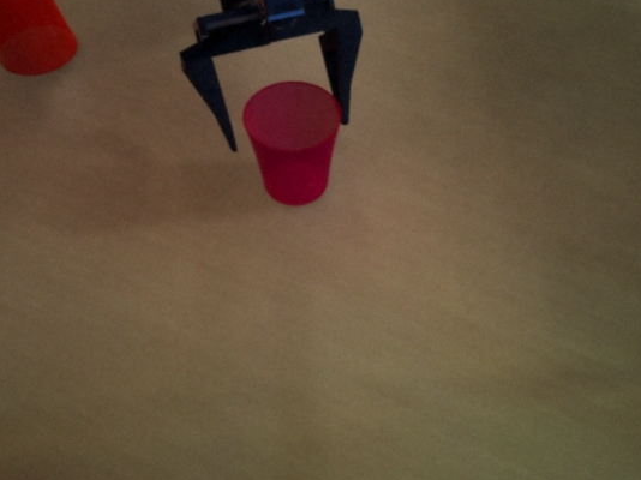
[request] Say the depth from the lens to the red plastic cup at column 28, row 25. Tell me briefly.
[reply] Somewhere near 67.7 cm.
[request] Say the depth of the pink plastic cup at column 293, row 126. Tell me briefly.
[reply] Somewhere near 61.8 cm.
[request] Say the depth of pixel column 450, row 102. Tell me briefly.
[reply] Somewhere near 68.8 cm.
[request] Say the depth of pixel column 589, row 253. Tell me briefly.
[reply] Somewhere near 58.4 cm.
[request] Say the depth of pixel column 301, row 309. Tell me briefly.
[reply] Somewhere near 55.7 cm.
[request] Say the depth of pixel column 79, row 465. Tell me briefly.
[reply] Somewhere near 49.0 cm.
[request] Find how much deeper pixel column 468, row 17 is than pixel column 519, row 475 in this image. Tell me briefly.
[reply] 28.3 cm.
